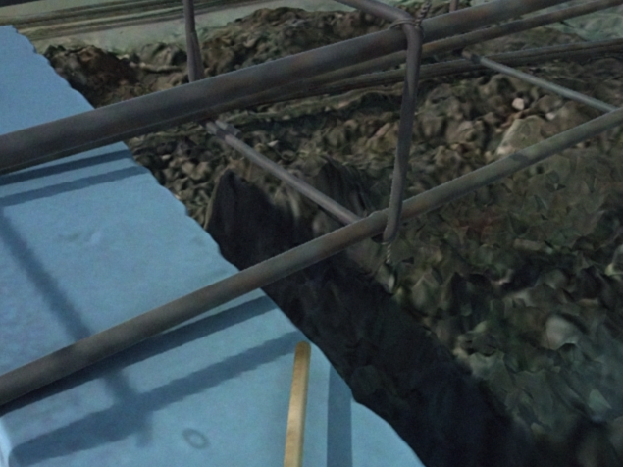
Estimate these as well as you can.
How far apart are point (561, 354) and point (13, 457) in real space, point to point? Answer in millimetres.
358 mm
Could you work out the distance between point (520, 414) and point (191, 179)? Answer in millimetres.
423 mm
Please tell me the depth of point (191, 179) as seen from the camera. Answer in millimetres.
713 mm
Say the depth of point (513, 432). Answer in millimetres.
403 mm
